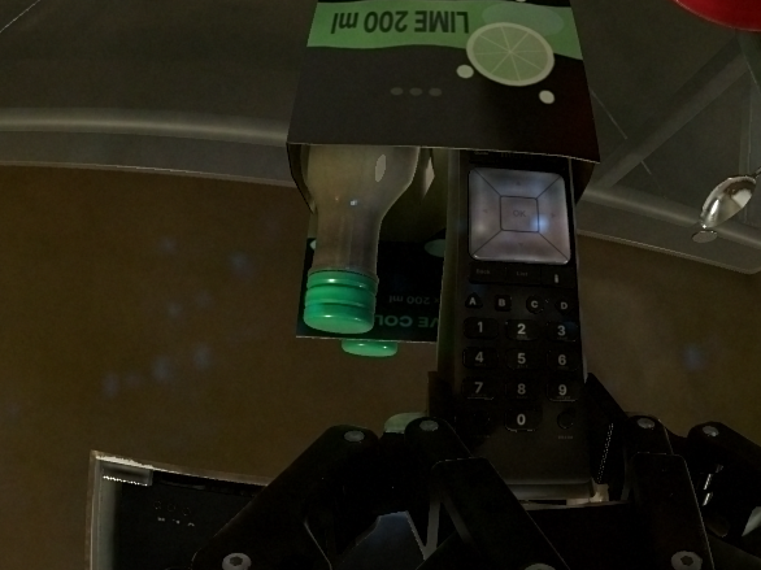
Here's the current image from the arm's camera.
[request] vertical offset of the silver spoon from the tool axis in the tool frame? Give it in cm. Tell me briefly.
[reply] 7.2 centimeters up in the tool frame.
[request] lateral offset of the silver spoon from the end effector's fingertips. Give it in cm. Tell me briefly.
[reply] 22.7 centimeters right, roughly.
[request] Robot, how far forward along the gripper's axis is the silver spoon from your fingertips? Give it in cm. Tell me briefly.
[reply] 21.6 centimeters in the pointing direction.
